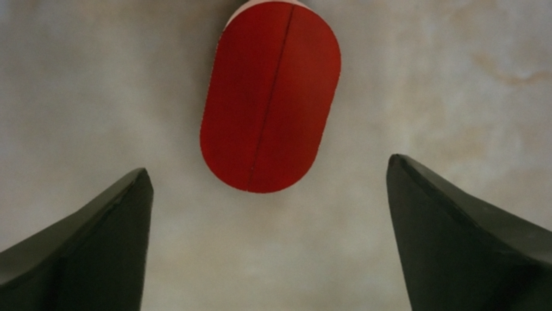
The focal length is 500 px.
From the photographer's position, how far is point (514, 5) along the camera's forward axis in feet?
0.609

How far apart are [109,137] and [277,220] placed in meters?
0.076

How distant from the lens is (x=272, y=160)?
0.551ft

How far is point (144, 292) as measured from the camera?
22.3cm

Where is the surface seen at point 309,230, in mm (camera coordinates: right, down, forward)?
(14, 32, 215)

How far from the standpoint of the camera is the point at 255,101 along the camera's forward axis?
6.32 inches

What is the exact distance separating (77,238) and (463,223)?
0.246 feet

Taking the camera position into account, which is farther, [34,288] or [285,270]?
[285,270]

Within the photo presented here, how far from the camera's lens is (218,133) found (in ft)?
0.538

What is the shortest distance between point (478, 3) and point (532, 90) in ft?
0.137

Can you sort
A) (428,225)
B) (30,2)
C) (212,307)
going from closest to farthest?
(428,225)
(30,2)
(212,307)

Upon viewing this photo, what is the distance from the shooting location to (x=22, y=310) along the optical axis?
0.254 feet

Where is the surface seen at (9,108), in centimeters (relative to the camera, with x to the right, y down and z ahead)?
(-10.2, -1.8, 19.2)

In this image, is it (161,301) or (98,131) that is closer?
(98,131)

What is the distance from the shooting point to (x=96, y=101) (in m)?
0.192

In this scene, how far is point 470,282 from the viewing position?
9.3 cm

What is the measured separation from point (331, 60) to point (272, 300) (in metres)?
0.119

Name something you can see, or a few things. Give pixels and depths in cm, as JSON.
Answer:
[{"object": "red oval block", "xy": [270, 143], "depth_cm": 16.6}]
